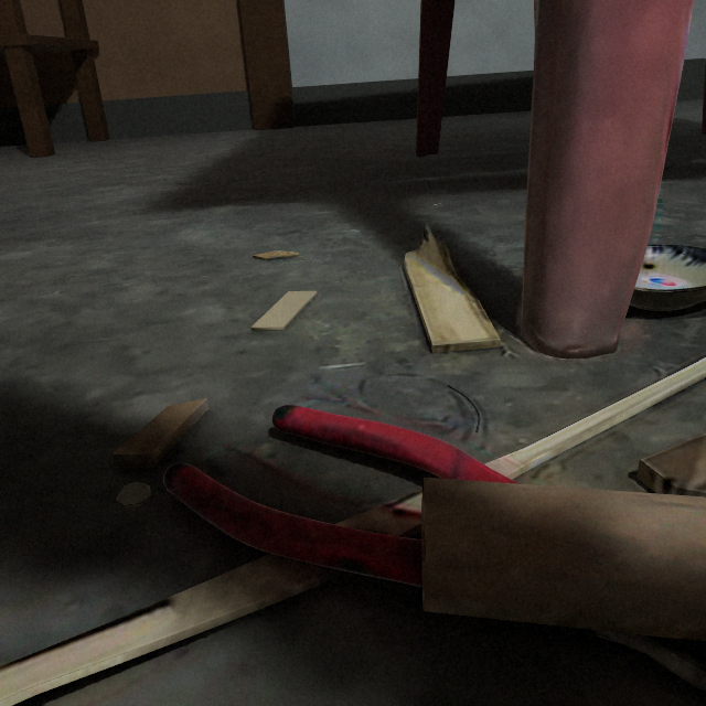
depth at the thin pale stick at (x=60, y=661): 178 millimeters
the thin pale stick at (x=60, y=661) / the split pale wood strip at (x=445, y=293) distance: 335 millimeters
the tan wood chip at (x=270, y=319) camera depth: 439 millimeters
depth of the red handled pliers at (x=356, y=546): 203 millimeters
